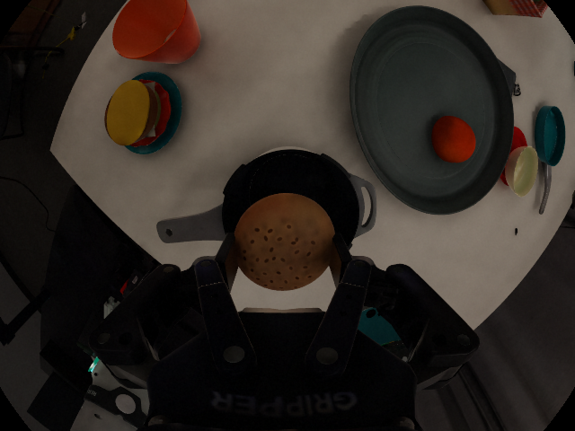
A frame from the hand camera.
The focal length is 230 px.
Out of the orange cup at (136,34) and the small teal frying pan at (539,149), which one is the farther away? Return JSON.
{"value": "small teal frying pan"}

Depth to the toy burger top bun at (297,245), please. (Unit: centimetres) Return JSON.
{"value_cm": 12.9}

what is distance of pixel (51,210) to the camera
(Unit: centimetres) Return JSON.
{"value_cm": 106.2}

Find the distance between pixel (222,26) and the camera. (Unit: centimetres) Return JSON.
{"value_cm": 18.9}

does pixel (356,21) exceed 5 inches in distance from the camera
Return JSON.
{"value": true}

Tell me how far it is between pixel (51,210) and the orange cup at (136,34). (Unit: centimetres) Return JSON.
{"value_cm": 183.4}

